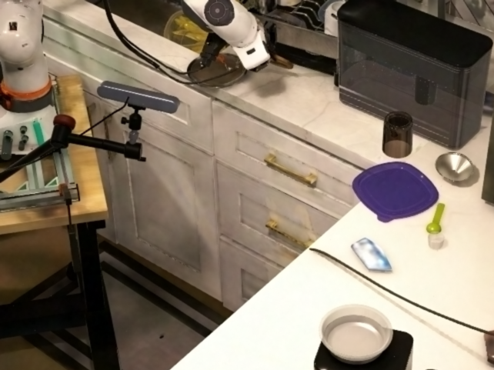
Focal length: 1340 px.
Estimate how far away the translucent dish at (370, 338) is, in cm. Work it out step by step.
Actual size ≈ 12.3 cm
Opposite edges: (332, 309), (379, 355)
Size in the image = √((379 − 332)² + (355 − 309)²) = 66 px
Depth = focal length × actual size ÷ size in the image = 1340 × 12.3 ÷ 66 = 249.7 cm
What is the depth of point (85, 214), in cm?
331.0
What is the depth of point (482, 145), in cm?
321.0
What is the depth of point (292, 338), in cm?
274.4
